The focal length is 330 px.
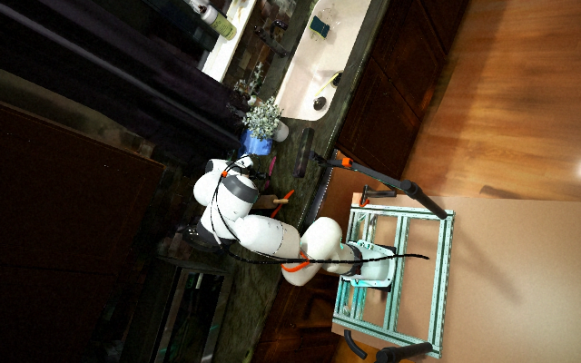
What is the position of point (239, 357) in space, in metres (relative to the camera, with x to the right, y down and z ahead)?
(-0.223, 0.763, 1.427)

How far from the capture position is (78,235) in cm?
113.5

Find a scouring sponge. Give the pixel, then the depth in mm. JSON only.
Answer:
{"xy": [313, 26], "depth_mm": 1883}

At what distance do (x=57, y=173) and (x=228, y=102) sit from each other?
0.890 meters

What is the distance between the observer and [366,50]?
4.967 feet

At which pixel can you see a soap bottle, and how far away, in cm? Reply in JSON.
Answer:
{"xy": [221, 27], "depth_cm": 167.9}

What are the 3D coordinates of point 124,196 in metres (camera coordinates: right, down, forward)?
(-0.612, 0.055, 1.215)

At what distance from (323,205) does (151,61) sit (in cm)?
97.7

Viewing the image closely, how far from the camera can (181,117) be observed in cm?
154.0

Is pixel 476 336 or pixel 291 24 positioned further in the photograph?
pixel 291 24

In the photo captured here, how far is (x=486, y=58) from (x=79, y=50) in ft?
7.282

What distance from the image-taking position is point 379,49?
5.179 feet

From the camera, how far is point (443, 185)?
6.600 feet

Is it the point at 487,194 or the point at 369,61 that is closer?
the point at 369,61

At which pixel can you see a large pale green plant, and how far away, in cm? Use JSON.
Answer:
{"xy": [276, 132], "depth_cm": 160.4}

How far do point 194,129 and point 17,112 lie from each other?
75.7cm

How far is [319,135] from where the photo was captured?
153.0 cm

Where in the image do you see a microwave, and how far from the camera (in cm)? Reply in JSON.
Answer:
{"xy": [172, 291], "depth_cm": 135.8}

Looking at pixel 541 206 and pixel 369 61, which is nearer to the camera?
pixel 541 206

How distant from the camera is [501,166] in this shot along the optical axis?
184.8 cm

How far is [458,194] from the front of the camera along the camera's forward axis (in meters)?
1.941
